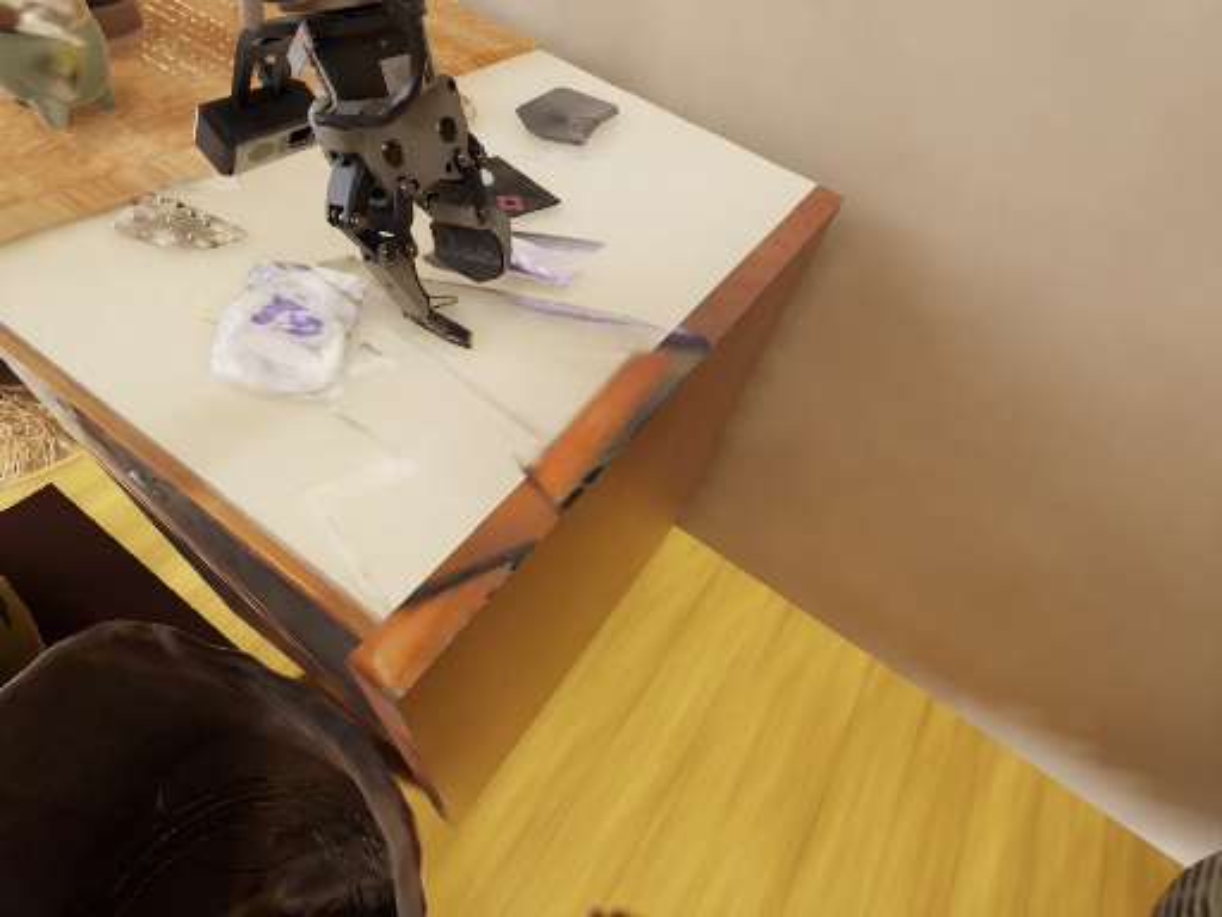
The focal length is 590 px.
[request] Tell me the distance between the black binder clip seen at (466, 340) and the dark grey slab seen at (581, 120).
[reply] It comes to 12.4 inches.
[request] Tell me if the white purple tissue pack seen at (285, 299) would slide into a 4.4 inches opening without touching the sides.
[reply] yes
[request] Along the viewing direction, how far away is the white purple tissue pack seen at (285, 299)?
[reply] Estimated at 15.3 inches.
